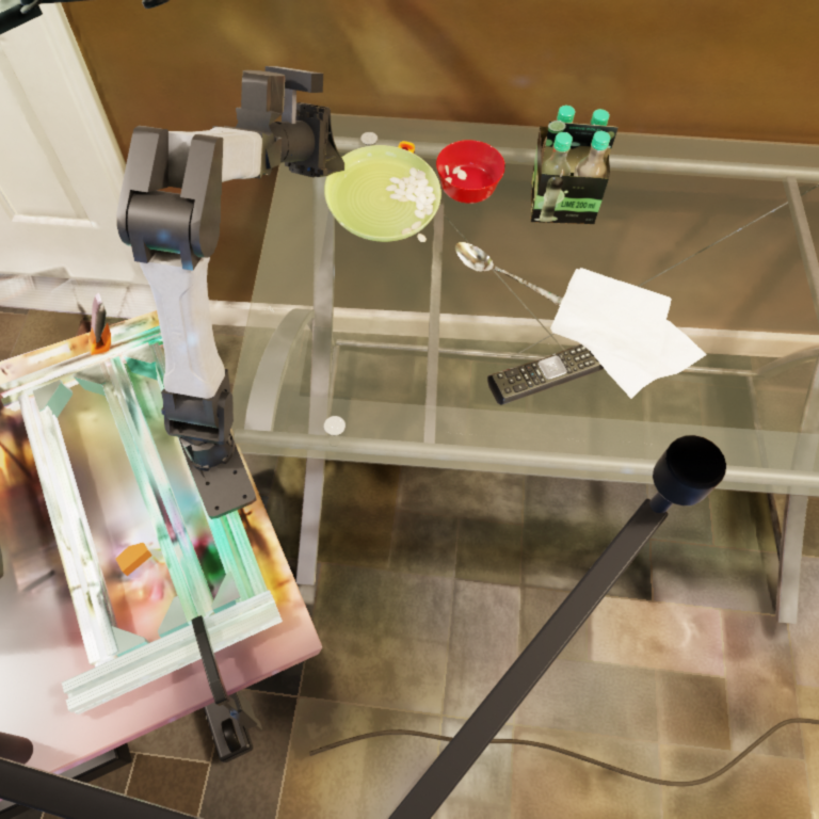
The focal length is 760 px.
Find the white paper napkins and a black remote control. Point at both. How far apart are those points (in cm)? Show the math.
White paper napkins: at (623, 308), depth ≈ 122.4 cm
Black remote control: at (580, 355), depth ≈ 115.1 cm
Gap across the image ≈ 11.8 cm
Depth gap = 122.4 - 115.1 = 7.3 cm
Distance = √(gap across the image² + depth gap²) = √(11.8² + 7.3²) = 13.9 cm
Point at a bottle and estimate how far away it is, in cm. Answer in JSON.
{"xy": [558, 163], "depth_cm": 120.7}
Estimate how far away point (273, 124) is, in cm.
107.6
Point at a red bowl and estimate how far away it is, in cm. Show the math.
Position in the image: (472, 157)
Opposite edges: (438, 155), (496, 185)
Apparent span = √((496 - 438)² + (185 - 155)²) = 65 px
Actual span ≈ 11.8 cm
Depth = focal length × actual span / apparent span = 760 × 11.8 / 65 = 138.0 cm
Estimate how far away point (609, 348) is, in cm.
115.5
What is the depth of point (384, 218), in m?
1.208
